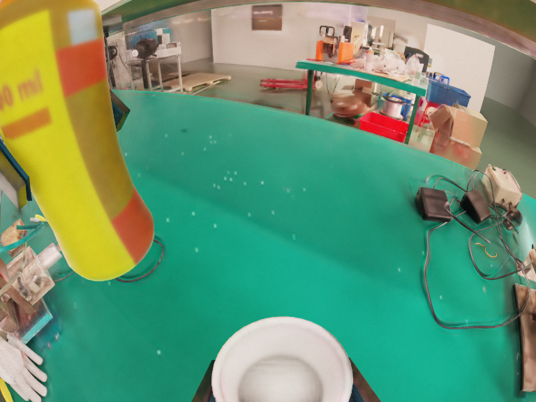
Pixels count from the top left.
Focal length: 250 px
[request] vertical offset, wrist-cam image, gripper line to the white glove
Give it in m. Just the number. Count up as positive.
[reply] -0.129
[request] Should the jaws be shifted right to match up with the white glove? (yes/no)
[reply] No
[request] What's the approach distance from the fingertips to the white glove (m)? Just the number.
[reply] 0.108
